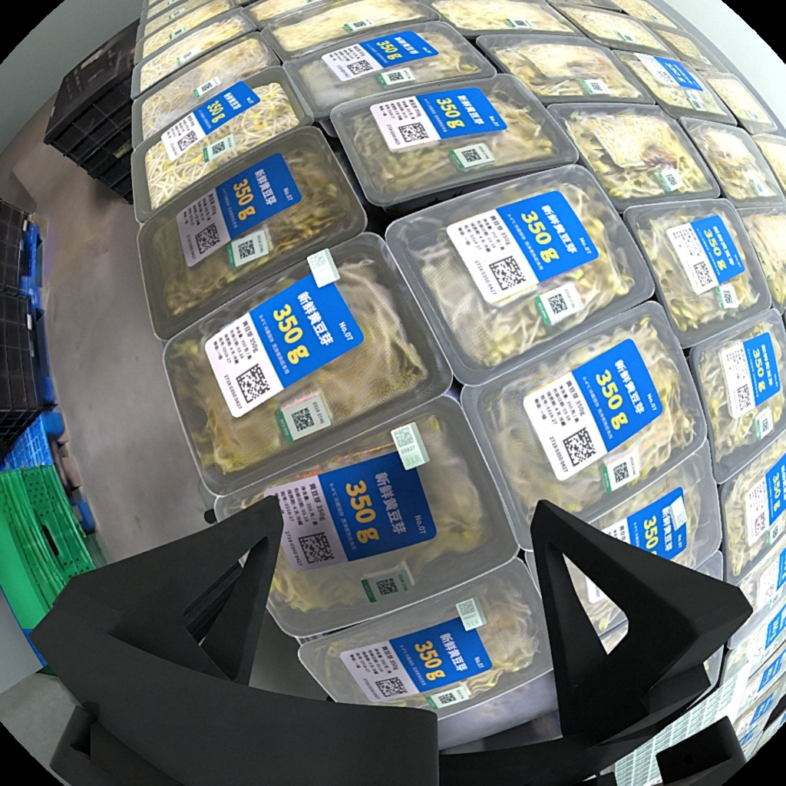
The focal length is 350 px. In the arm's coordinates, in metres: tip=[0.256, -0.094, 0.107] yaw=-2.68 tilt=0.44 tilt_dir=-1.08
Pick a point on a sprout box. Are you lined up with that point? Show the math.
Sprout box: at (305, 38)
Spot straight below the gripper: (408, 468)
Error right in the picture ≈ -0.111 m
Error up in the picture ≈ 0.417 m
Picture right, in the arm's axes = (cos(yaw), sin(yaw)) = (cos(-2.68), sin(-2.68)) = (-0.895, -0.445)
Picture up, in the arm's axes = (-sin(yaw), cos(yaw)) = (0.445, -0.895)
Move = error right × picture right + error up × picture up = -0.111 × (-0.895, -0.445) + 0.417 × (0.445, -0.895) = (0.285, -0.324) m
New position = tip + move = (0.256, -0.094) + (0.285, -0.324) = (0.541, -0.418) m
Length of the move = √(0.285² + (-0.324)²) = 0.432 m
Lined up (within 0.02 m)? 0.432 ≥ 0.02, so no
